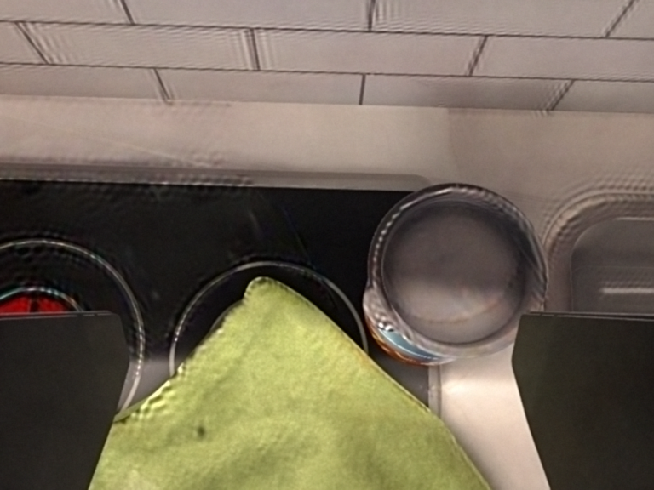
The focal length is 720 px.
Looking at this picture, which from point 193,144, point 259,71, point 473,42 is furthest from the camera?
point 193,144

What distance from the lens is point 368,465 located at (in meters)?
0.31

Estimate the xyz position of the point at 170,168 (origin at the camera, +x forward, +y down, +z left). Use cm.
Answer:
(36.2, -3.9, 7.8)

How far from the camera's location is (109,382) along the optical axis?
0.371 feet

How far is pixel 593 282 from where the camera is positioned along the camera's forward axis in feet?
1.30

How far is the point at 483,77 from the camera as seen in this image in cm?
34.1

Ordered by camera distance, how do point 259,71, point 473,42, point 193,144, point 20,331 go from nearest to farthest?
point 20,331
point 473,42
point 259,71
point 193,144

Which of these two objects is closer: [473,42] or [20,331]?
[20,331]

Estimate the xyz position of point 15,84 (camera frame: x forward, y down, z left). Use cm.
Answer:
(36.1, -8.0, 15.6)

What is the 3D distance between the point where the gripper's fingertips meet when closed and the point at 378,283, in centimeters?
13.9

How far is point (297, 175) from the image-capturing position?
0.36 meters

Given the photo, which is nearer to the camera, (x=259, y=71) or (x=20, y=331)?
(x=20, y=331)

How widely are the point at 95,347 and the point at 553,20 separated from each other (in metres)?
0.25

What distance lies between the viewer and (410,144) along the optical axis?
1.211 feet

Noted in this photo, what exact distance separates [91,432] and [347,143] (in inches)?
10.97

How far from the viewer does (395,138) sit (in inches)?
14.56

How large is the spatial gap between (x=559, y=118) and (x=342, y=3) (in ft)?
0.49

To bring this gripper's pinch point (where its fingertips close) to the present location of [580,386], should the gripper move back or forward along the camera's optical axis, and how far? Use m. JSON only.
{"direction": "back", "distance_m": 0.029}

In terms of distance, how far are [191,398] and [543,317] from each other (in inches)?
9.54

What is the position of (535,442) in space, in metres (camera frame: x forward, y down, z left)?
(0.111, 0.031, -0.032)

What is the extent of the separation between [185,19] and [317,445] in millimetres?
187

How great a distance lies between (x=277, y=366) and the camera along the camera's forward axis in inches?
12.83

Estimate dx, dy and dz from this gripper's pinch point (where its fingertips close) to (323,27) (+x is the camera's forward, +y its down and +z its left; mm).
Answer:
(179, -106, 0)

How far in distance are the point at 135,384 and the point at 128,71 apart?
148 millimetres

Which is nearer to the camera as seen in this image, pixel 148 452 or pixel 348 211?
pixel 148 452

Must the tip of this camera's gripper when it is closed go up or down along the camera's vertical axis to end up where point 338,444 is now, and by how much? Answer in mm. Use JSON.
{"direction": "down", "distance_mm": 71}

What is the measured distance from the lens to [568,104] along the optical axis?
1.202 ft
